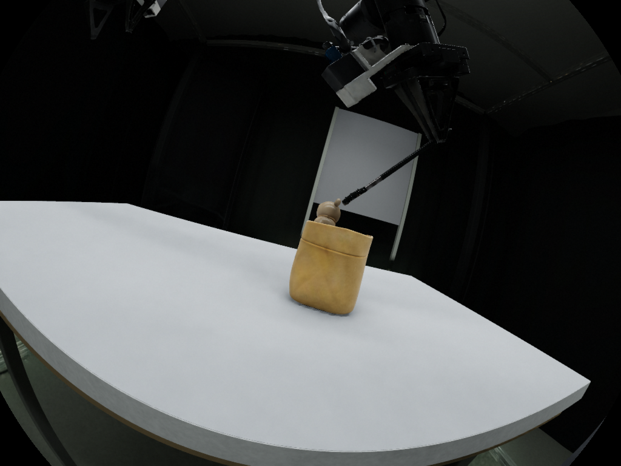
The distance from the camera to the black eyebrow brush at [390, 172] is 9.2 inches.
The photo places the tan round pot at [325, 289] at a depth of 8.1 inches.
In camera coordinates, point [524, 207] has a depth of 48.6 inches.
The camera is separated from point [564, 240] by 34.1 inches.
Seen from the camera, point [435, 59] lies at a depth of 7.4 inches.
Measured from the camera, point [56, 298] is 3.2 inches away.
Depth comparison of point [381, 26] and point [492, 316]: the farther is point [492, 316].
